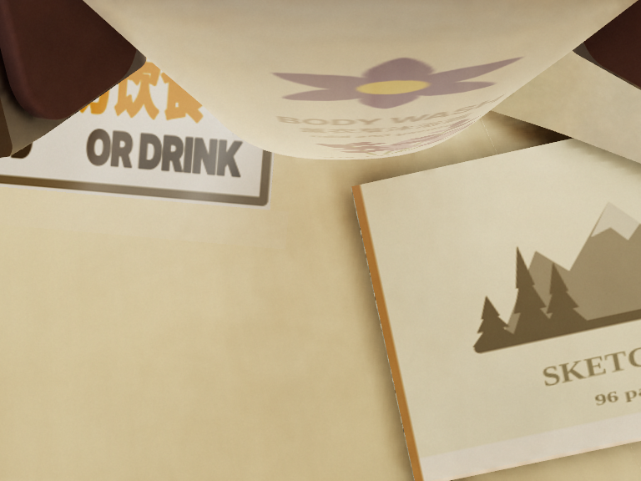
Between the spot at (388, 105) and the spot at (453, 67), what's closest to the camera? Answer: the spot at (453, 67)
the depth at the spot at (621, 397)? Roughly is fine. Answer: 30 cm
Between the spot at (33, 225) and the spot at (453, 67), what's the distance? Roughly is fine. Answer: 25 cm
